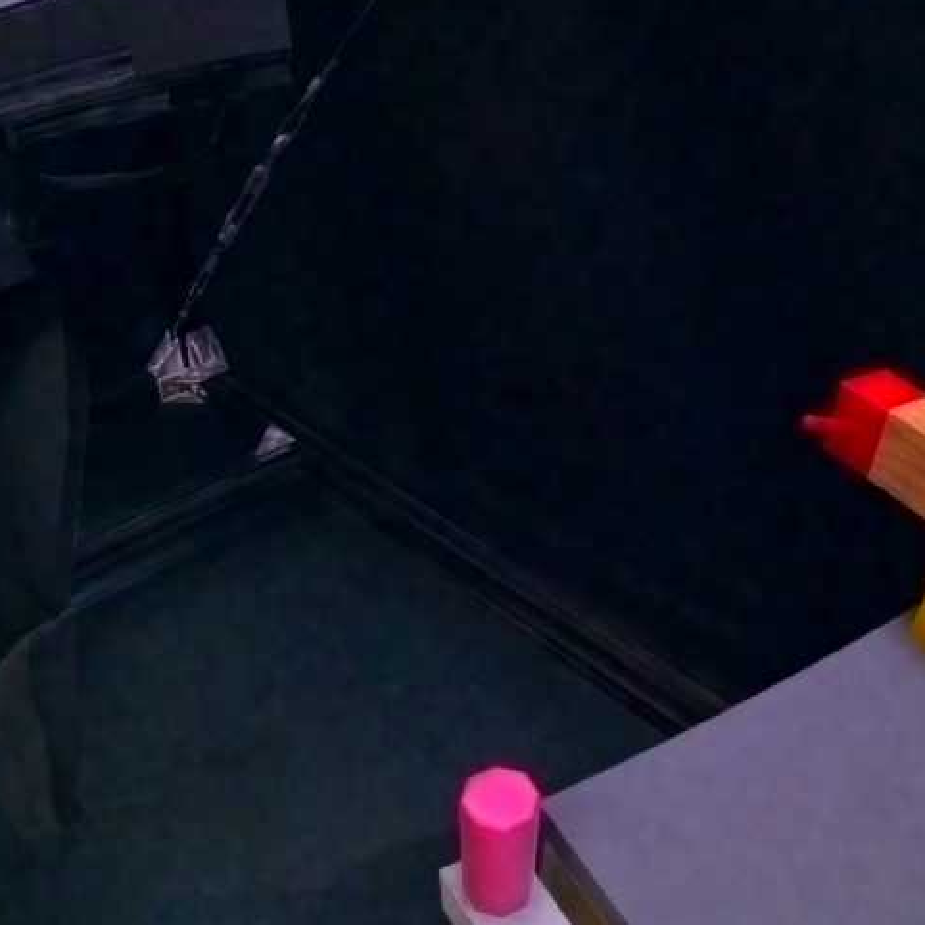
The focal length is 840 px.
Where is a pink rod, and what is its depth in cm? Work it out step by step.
Position in the image: (492, 860)
Opposite edges: (460, 838), (537, 845)
Span in the image = √((537 - 460)² + (845 - 838)²) = 77 px
Physical span ≈ 1.2 cm
Distance from the camera = focal length × physical span / span in the image = 840 × 1.2 / 77 = 13.1 cm
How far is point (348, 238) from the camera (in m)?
0.425
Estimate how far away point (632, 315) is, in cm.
31.1
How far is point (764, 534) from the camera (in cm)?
30.6
